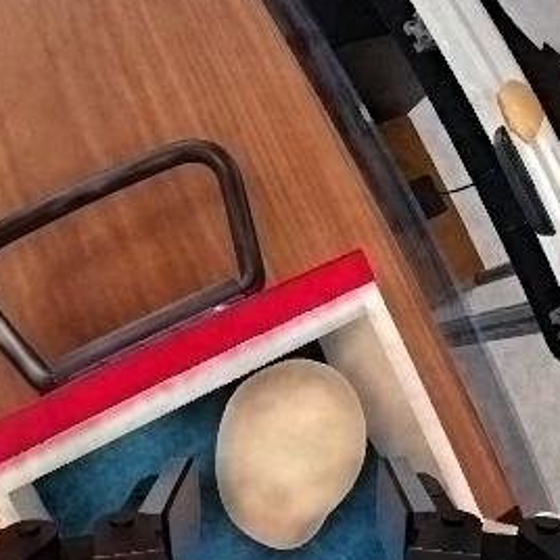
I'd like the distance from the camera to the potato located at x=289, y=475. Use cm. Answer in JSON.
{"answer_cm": 14.3}
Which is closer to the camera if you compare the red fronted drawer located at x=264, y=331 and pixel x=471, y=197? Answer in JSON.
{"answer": "red fronted drawer located at x=264, y=331"}
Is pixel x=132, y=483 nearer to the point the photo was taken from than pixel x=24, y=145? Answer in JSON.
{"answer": true}
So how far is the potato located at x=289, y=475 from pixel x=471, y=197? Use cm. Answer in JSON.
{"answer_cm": 100.4}
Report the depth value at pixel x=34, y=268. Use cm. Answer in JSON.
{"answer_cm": 21.1}
